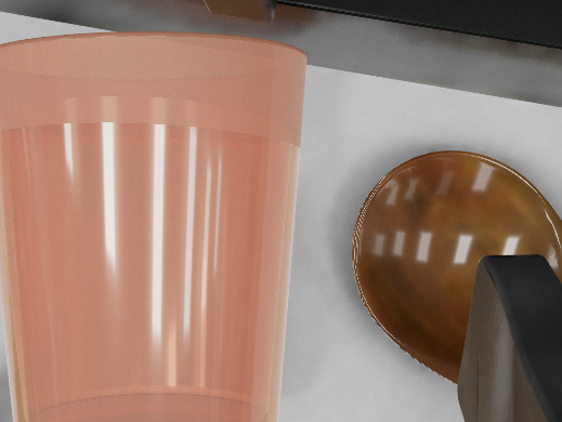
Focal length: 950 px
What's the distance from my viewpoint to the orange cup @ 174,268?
About 0.183 metres from the camera.

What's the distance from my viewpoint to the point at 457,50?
About 0.206 metres from the camera.

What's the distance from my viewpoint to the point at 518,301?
About 0.100 metres from the camera.

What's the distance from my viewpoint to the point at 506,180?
About 0.232 metres from the camera.

